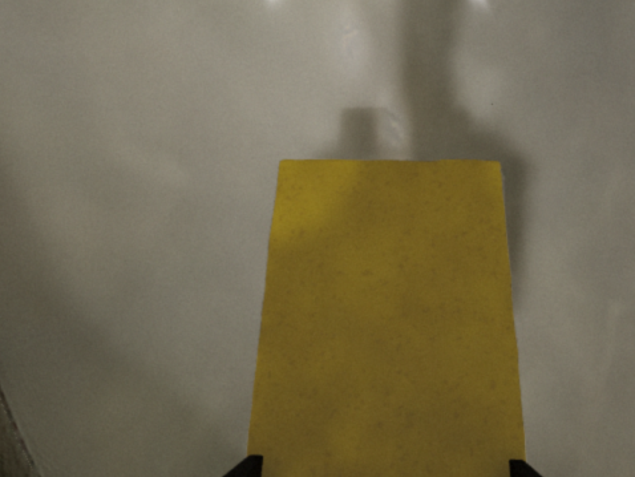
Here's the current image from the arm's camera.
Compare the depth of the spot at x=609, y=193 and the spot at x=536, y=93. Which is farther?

The spot at x=536, y=93, it's more distant.

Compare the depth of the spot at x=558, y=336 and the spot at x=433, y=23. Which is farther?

The spot at x=433, y=23, it's more distant.

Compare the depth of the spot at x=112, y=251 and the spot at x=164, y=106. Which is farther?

The spot at x=164, y=106, it's more distant.

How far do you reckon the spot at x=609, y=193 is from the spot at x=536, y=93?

Around 2.5 in, point to point.

